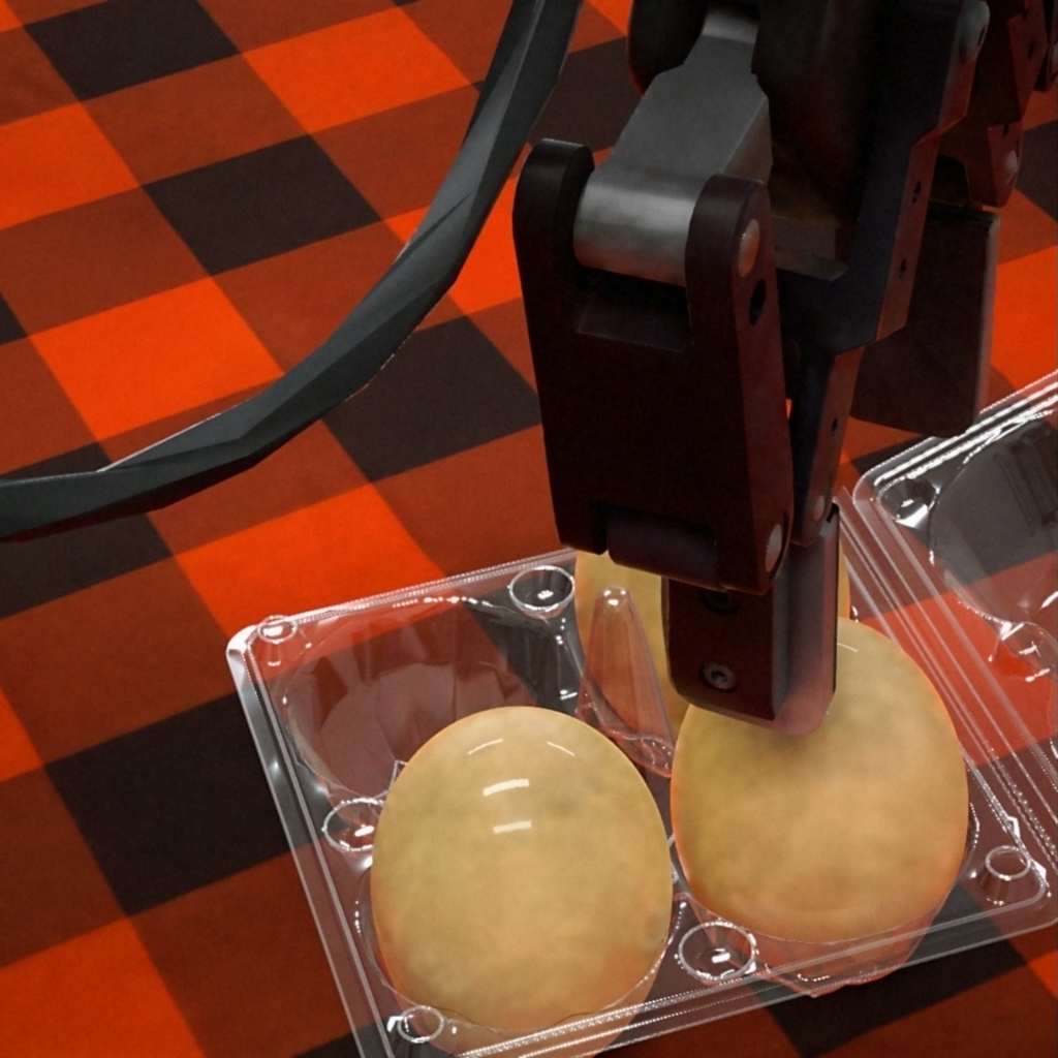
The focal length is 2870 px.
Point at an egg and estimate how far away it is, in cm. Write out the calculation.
Location: (500, 803)
Edges: (521, 706), (521, 1028)
Size in pixels = 1028 − 706 = 322 px
Real size ≈ 4.6 cm
Depth = focal length × real size ÷ size in pixels = 2870 × 4.6 ÷ 322 = 41.0 cm
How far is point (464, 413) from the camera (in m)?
0.567
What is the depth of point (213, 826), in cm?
48.5
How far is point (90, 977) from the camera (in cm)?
46.2
